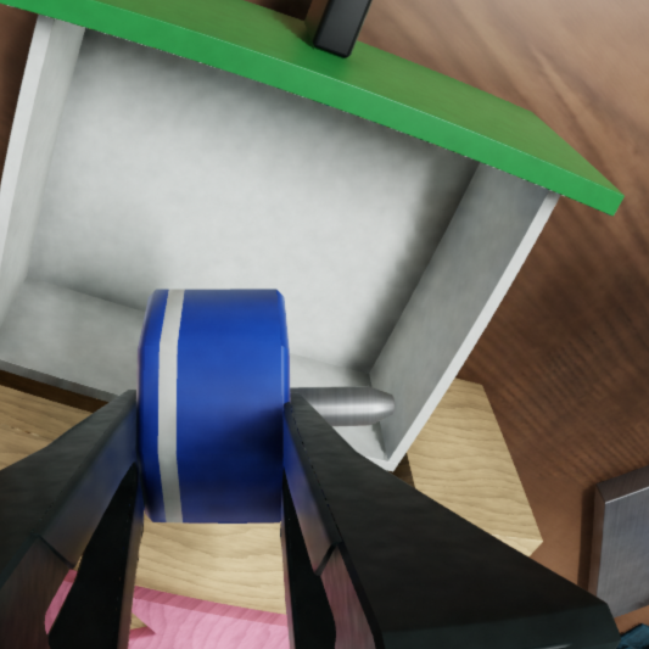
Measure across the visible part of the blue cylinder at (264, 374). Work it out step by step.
Real span: about 4.4 cm
Edges: (264, 288), (264, 523)
Span in pixels = 523 - 288 = 235 px
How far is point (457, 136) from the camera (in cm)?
14.3
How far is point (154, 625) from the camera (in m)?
0.20
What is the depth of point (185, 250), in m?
0.22
